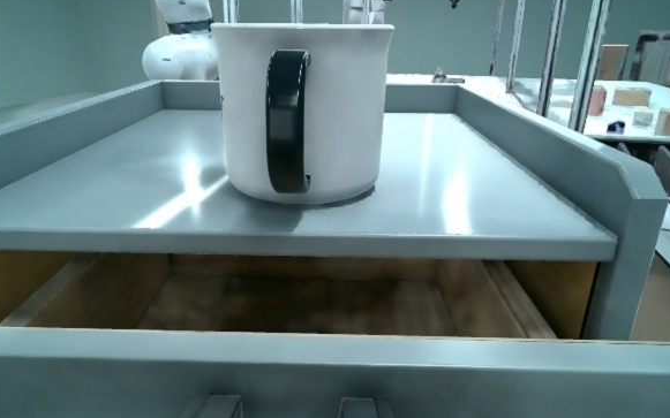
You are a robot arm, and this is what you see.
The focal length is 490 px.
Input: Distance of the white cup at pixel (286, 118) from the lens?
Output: The depth is 0.196 meters.
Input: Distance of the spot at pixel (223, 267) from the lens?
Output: The depth is 0.478 meters.
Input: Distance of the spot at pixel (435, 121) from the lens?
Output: The depth is 0.485 meters.
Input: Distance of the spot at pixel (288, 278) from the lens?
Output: The depth is 0.481 meters.
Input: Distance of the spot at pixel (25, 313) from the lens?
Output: The depth is 0.262 meters.
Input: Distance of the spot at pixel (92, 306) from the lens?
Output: The depth is 0.325 meters.
